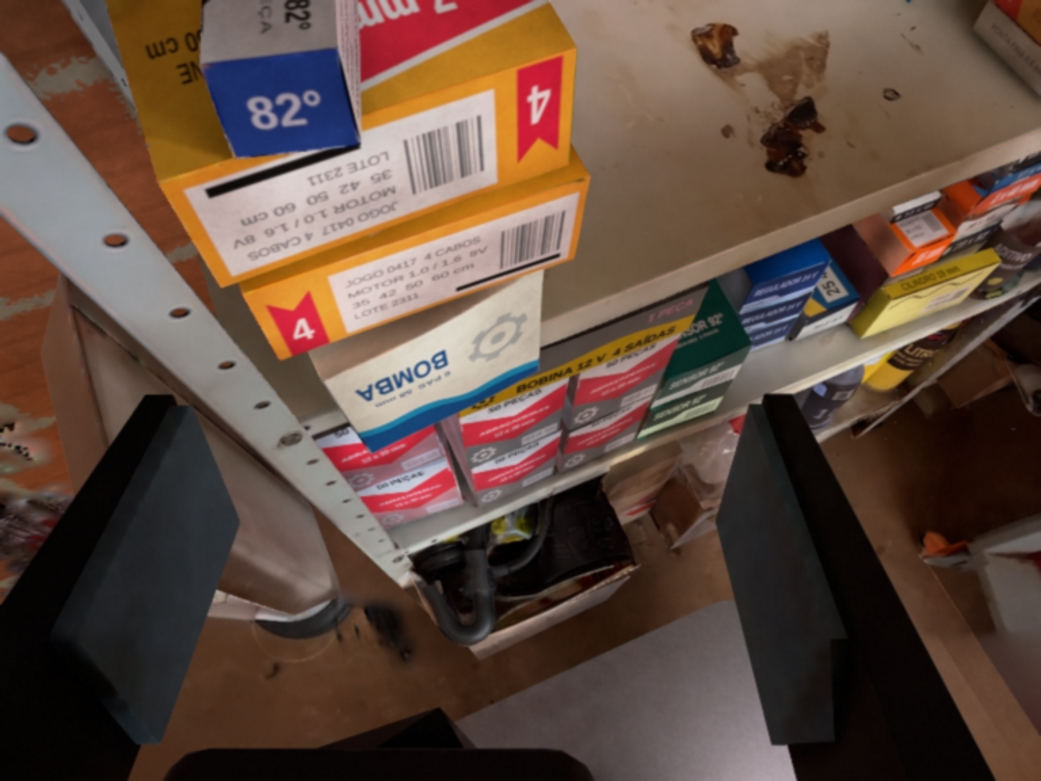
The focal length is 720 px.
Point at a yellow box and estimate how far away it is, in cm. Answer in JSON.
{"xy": [931, 284], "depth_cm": 79.8}
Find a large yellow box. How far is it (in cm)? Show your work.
Position in the image: (477, 248)
Edge pixels: (261, 330), (586, 195)
Size in the image = sqrt((586 - 261)**2 + (330 - 195)**2) = 352 px
Actual size ~ 13.9 cm
Distance = focal length * actual size / size in the image = 720 * 13.9 / 352 = 28.4 cm
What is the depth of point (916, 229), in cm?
75.0
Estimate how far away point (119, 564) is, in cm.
8.8
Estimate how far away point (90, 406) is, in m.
0.256
